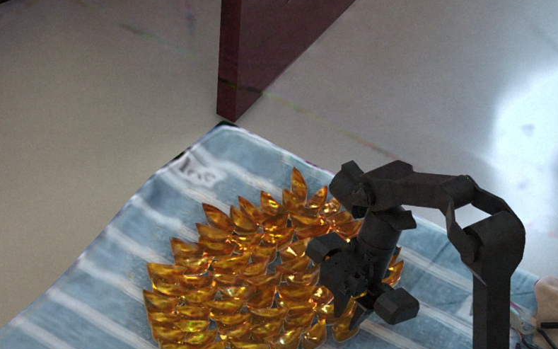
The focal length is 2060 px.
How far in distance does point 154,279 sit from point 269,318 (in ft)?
0.598

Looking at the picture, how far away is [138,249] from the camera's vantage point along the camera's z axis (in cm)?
312.8

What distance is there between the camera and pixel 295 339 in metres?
2.995

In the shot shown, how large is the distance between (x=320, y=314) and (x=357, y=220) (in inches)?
7.73

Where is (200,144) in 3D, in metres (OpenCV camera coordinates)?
(-0.125, -0.047, 3.279)

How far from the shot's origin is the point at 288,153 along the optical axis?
3.292 m

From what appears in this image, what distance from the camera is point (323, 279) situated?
9.568ft

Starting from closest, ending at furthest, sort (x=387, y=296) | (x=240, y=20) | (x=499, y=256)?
(x=499, y=256) → (x=387, y=296) → (x=240, y=20)

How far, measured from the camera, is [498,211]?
106.50 inches

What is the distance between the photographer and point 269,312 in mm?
3028

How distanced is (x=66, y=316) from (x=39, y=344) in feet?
0.211

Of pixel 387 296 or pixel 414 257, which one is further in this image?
pixel 414 257

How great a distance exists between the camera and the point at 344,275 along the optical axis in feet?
9.518

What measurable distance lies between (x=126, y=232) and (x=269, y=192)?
9.49 inches

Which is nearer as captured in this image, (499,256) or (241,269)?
(499,256)

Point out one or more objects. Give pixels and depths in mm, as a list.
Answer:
- black handled scissors (518, 323): 3063 mm

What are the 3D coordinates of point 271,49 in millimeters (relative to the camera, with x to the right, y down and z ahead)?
(-15, -241, 3991)

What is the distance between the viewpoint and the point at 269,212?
316.3cm
